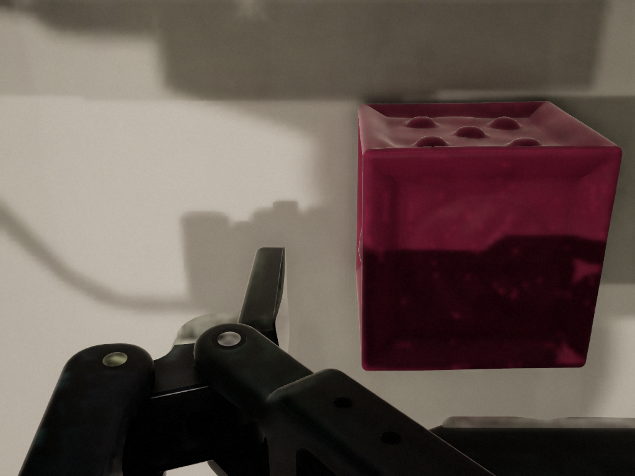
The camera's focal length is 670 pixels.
In this image, the depth of the magenta cube at (500,240) is roughly 14.8 cm.
Looking through the camera, the spot at (75,70) is about 18.5 cm away.
The spot at (336,49) has a depth from the camera of 18.2 cm.
The distance between the lens and the spot at (293,80) is 18.5 cm.
Of the spot at (221,468) and the spot at (267,232), the lower depth value goes to the spot at (221,468).
The spot at (75,70) lies at a distance from the magenta cube at (500,240) of about 12.2 cm.
